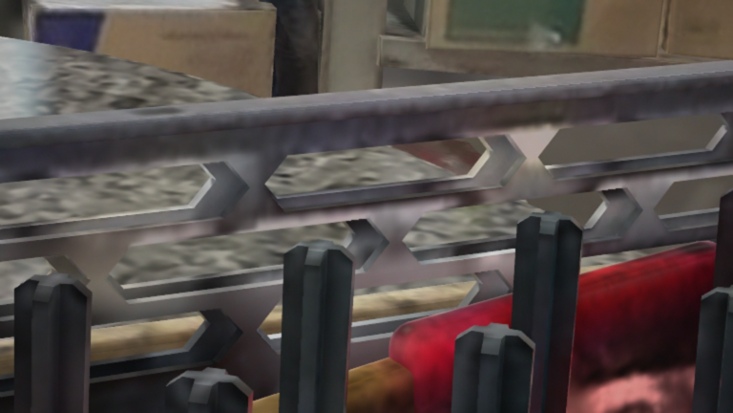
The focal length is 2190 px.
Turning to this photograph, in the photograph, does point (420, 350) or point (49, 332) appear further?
point (420, 350)

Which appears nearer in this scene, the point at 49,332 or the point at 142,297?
the point at 49,332

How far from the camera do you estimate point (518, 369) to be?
14.16 inches

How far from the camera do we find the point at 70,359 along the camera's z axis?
37.5cm

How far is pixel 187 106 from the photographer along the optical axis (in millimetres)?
436

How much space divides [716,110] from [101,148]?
0.158 metres

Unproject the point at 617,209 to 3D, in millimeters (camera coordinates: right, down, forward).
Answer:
(58, 1, 508)

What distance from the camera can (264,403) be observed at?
0.424 meters

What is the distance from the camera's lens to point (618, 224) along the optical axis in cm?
50.9

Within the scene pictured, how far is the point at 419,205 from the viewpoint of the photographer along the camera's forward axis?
46.5 centimetres

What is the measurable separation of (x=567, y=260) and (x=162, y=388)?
8.5 centimetres

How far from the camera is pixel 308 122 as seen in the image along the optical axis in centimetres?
44.4

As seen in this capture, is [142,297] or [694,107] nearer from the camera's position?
[142,297]

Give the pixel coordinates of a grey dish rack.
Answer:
[116,140]

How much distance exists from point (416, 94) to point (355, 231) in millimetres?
32

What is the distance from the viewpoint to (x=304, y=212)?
1.474 feet

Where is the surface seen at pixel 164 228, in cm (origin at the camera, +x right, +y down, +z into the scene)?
(-4.0, 0.4, 43.2)

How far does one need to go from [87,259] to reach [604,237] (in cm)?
13.2
